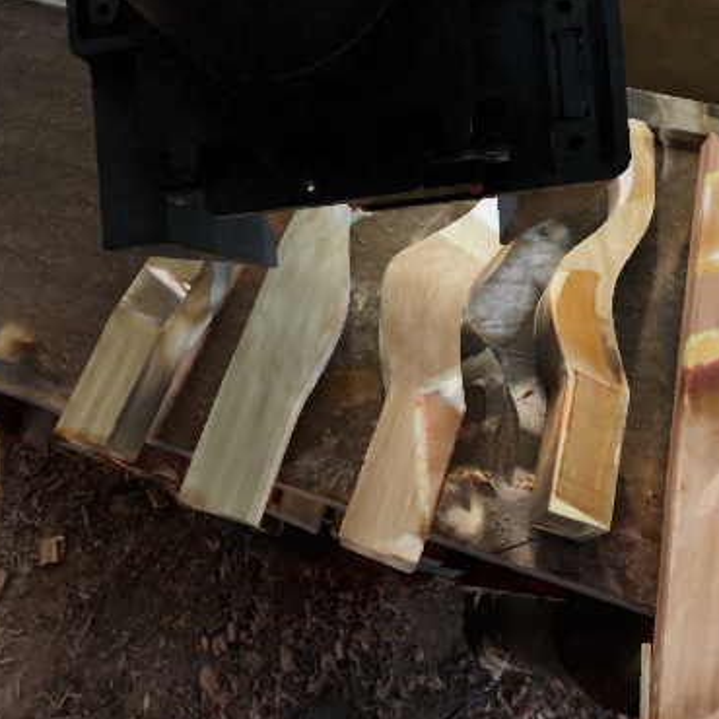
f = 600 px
Q1. How big is the depth gap between the reddish wooden plank at [696, 648] and the surface at [391, 76]? Give it in cm. Format: JSON
A1. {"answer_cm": 29.6}

Q2. How big is the depth gap between the surface at [461, 302] and the surface at [552, 45]? Give it in cm. Format: JSON
A2. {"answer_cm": 31.4}

Q3. How big is the depth gap between the surface at [94, 57] and the surface at [181, 80]? Give it in cm. Format: JSON
A3. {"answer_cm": 2.6}

Q4. How far does the large leg blank at [302, 300] lie from the point of view of this shot? Give it in cm. Format: JSON
A4. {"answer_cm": 46.7}

Q5. Tell me how far into the scene the surface at [628, 181] sits, measured from the camera. Give it in cm. Format: JSON
A5. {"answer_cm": 55.8}

Q6. i need the depth for the curved wooden furniture leg at [574, 471]
Give it in cm. Format: JSON
A6. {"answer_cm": 42.6}

Q7. Say whether the surface at [490, 45] is located less than 9.2 cm from the camera that shot this. Format: JSON
A7. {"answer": false}

Q8. The large leg blank at [302, 300] and the surface at [461, 302]: distance? Give it in cm. Format: JSON
A8. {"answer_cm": 12.2}

